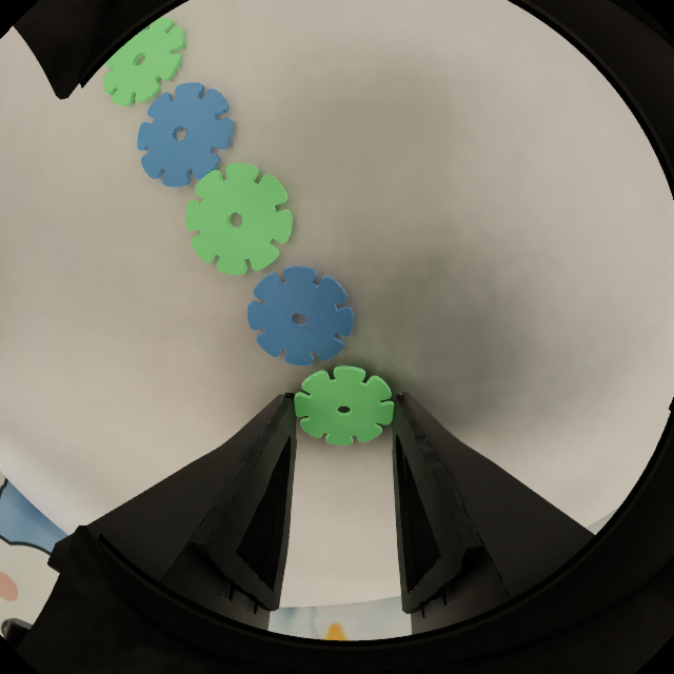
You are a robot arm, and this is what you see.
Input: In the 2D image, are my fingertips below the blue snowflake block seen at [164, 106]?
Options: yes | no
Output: yes
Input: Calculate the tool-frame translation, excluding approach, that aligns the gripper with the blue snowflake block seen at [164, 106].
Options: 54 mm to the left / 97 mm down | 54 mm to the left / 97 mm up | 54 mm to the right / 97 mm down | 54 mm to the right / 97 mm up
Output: 54 mm to the left / 97 mm up
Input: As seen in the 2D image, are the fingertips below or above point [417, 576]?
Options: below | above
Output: above
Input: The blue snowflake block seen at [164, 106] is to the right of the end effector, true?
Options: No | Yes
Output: No
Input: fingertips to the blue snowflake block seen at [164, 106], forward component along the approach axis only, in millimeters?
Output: 16 mm.
